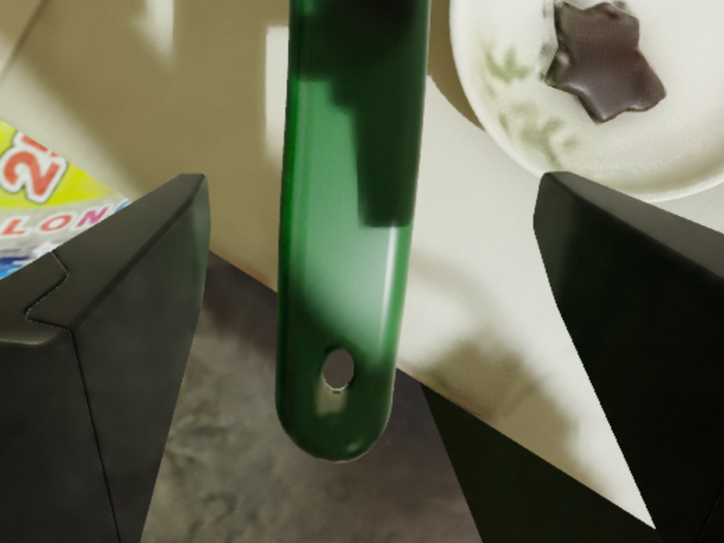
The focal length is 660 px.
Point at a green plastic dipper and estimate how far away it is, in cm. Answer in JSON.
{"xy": [344, 259], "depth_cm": 14.0}
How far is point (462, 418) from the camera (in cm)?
72.8
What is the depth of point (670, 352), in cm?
7.5
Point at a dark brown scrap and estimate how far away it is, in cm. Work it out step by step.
Location: (613, 50)
Edge pixels: (573, 4), (617, 116)
Size in the image = √((617 - 573)² + (116 - 4)²) = 120 px
Physical size ≈ 4.0 cm
Depth = focal length × physical size / size in the image = 660 × 4.0 / 120 = 22.0 cm
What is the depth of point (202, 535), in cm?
108.8
